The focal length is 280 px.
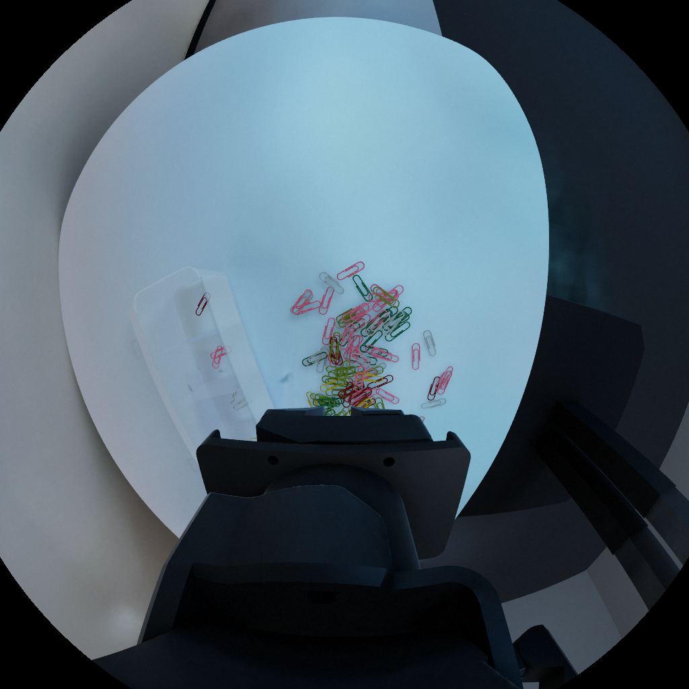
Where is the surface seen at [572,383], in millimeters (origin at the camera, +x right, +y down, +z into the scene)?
(537, 91, 498)

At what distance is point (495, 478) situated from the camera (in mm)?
576

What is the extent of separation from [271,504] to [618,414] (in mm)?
955

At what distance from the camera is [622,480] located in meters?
0.269

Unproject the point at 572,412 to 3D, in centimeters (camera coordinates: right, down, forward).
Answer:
(50.2, 15.0, 45.6)

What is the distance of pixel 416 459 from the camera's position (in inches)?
3.50

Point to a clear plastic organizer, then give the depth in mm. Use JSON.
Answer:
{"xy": [227, 323], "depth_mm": 235}

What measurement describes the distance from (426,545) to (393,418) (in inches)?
2.43

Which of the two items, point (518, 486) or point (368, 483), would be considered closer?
point (368, 483)

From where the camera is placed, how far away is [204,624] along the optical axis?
0.033 m

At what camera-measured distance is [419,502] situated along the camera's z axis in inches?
3.64

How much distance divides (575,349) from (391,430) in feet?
2.048

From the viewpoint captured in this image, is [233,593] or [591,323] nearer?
[233,593]

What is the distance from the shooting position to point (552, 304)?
45.3 centimetres

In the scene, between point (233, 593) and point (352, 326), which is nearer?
point (233, 593)

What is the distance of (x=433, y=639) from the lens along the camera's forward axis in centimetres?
3.1

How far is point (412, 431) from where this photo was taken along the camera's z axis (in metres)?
0.100

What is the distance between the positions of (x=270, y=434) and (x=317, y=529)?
0.193ft
